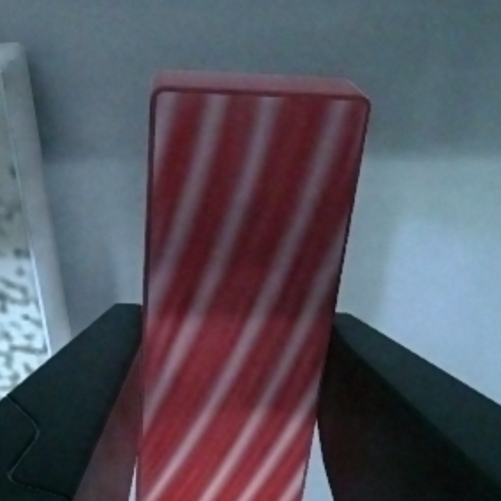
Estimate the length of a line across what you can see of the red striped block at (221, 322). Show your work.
Physical size ≈ 2.5 cm
Opposite edges: (141, 319), (331, 328)
Size in the image = sqrt((331 - 141)^2 + (328 - 319)^2) = 190 px
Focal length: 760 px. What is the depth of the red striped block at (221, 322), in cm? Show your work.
Distance from the camera = focal length * physical size / size in the image = 760 * 2.5 / 190 = 10.0 cm
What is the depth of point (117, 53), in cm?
13.0
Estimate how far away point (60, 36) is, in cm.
12.8
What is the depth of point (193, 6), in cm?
12.6
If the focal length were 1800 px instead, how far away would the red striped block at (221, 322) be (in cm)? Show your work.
Distance from the camera = focal length * physical size / size in the image = 1800 * 2.5 / 190 = 23.7 cm
